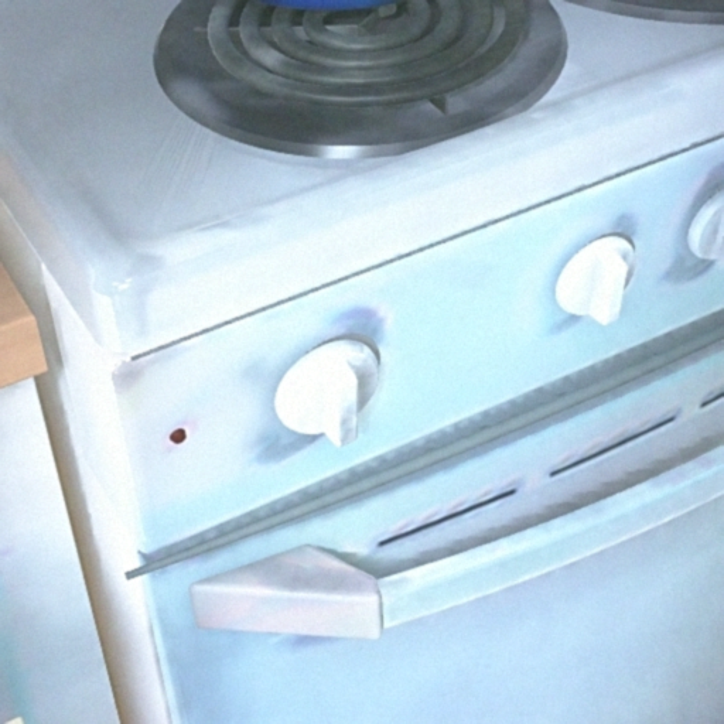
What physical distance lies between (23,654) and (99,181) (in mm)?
261

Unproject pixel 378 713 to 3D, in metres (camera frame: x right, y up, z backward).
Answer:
(0.008, -0.175, -0.736)

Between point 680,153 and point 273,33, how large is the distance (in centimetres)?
17.7

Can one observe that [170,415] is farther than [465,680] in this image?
No

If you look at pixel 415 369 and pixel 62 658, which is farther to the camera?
pixel 62 658

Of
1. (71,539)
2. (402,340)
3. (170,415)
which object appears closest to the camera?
(170,415)

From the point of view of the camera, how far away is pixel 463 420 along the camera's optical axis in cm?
67.5

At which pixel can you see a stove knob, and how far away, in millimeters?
(333,410), 574 millimeters

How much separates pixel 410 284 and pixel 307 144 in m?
0.067

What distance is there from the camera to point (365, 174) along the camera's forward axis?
553 mm

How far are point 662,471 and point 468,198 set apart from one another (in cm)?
23.0

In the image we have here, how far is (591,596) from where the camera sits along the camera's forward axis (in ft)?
2.507

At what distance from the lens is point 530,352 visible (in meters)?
0.650

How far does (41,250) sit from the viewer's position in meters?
0.565

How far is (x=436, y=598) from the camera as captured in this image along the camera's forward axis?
2.085 ft

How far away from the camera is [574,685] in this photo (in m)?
0.805

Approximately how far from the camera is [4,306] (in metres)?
0.558

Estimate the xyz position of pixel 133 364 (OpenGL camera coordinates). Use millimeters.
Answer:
(-82, -1, -530)
